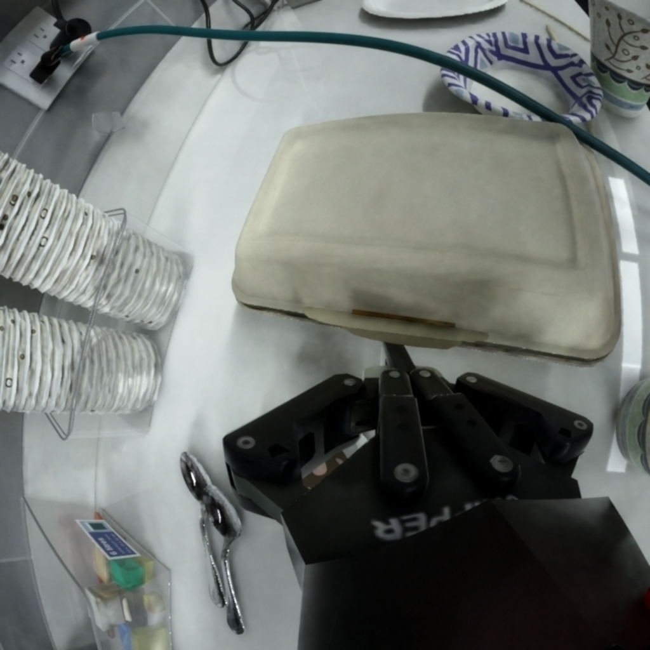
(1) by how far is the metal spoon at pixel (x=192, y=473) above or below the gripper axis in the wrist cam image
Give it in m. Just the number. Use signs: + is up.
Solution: -0.133
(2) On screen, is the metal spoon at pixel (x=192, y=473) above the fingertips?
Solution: no
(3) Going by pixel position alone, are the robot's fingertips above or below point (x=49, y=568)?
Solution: above
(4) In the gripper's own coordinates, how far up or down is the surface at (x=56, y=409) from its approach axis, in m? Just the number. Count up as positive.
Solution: -0.067
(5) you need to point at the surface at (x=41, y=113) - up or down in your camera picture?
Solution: up
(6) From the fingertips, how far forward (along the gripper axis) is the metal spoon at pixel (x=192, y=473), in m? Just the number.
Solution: 0.029
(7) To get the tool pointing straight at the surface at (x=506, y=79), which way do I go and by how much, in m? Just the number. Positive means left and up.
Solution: [-0.139, +0.226]
